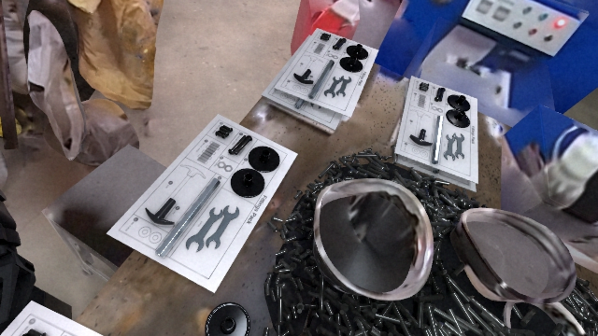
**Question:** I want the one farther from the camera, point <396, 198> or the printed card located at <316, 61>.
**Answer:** The printed card located at <316, 61> is the farther one.

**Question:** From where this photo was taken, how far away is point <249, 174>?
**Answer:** The depth is 67.8 cm.

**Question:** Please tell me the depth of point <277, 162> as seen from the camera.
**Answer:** 74.0 cm from the camera.

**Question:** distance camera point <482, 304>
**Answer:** Roughly 56.0 cm.

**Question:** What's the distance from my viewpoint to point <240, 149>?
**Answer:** Roughly 72.9 cm from the viewpoint.

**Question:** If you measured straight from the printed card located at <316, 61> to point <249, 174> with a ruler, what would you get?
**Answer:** Roughly 47.8 cm in a straight line.

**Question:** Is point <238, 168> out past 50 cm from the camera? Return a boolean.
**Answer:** True

